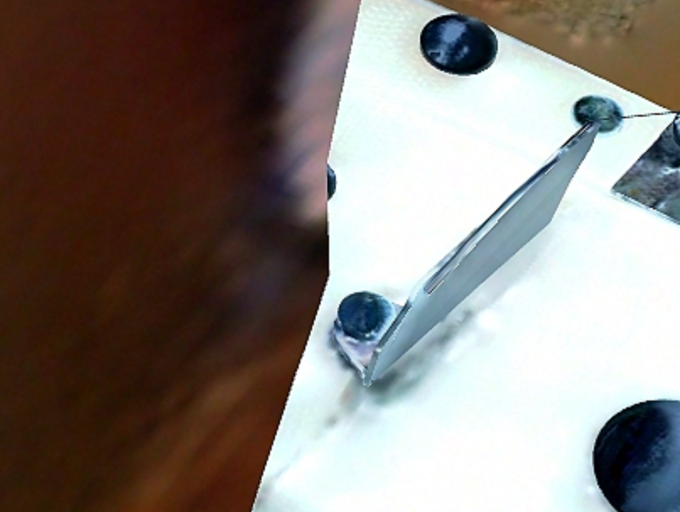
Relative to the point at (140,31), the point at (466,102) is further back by 11 cm.
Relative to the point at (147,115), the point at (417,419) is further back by 7 cm.
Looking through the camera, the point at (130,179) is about 34 cm away.
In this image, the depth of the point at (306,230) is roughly 34 cm.
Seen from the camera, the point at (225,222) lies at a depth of 34 cm.
